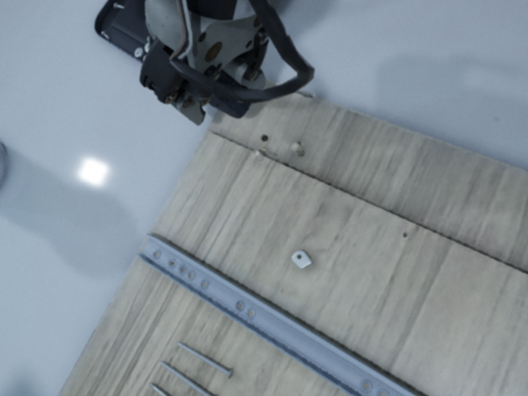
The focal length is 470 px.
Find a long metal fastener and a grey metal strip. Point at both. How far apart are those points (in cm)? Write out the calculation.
Long metal fastener: pixel (197, 388), depth: about 31.8 cm
Grey metal strip: pixel (345, 366), depth: about 29.3 cm
Difference across the image: about 9.7 cm
Depth difference = 31.8 - 29.3 = 2.5 cm
Total distance = sqrt(difference across the image^2 + depth difference^2) = sqrt(9.7^2 + 2.5^2) = 10.0 cm
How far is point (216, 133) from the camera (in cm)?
39.6
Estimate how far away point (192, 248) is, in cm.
35.5
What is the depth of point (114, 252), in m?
0.42
